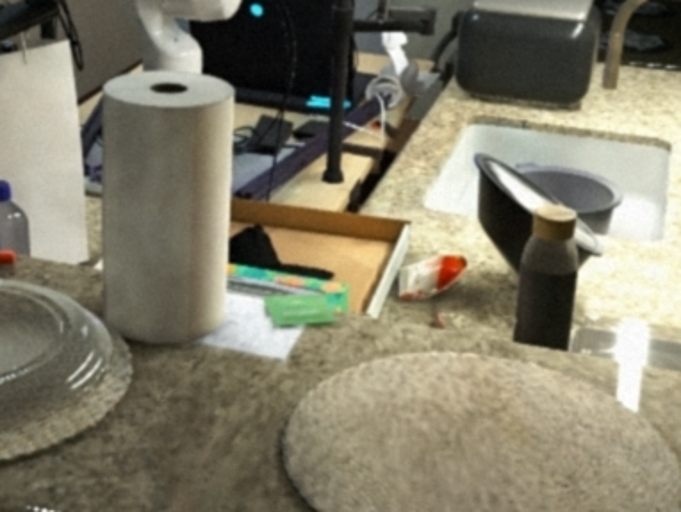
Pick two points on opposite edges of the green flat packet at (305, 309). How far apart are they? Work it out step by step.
True size ~ 7.4 cm
Edge pixels: (269, 311), (329, 308)
Apparent size = sqrt((329 - 269)**2 + (311 - 308)**2) = 60 px
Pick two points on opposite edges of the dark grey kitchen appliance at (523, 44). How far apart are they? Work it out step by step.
True size ~ 29.3 cm
Edge pixels: (456, 37), (596, 53)
Apparent size = sqrt((596 - 456)**2 + (53 - 37)**2) = 141 px
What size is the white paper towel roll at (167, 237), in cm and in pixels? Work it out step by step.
True size ~ 30.8 cm
Edge pixels: (167, 71), (167, 344)
Apparent size = 344 - 71 = 273 px
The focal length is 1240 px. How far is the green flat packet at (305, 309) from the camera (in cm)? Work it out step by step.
Distance = focal length * true size / apparent size = 1240 * 7.4 / 60 = 152.9 cm
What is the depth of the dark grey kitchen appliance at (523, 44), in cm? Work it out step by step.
Distance = focal length * true size / apparent size = 1240 * 29.3 / 141 = 257.7 cm
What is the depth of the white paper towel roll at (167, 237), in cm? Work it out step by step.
Distance = focal length * true size / apparent size = 1240 * 30.8 / 273 = 139.9 cm
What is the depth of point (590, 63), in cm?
260.2
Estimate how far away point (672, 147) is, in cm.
245.8
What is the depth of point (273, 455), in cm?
121.9
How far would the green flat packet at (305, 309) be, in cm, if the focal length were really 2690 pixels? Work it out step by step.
Distance = focal length * true size / apparent size = 2690 * 7.4 / 60 = 331.8 cm
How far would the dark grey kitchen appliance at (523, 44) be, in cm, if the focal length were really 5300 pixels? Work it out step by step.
Distance = focal length * true size / apparent size = 5300 * 29.3 / 141 = 1101.3 cm
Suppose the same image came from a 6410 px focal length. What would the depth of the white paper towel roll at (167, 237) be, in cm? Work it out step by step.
Distance = focal length * true size / apparent size = 6410 * 30.8 / 273 = 723.2 cm
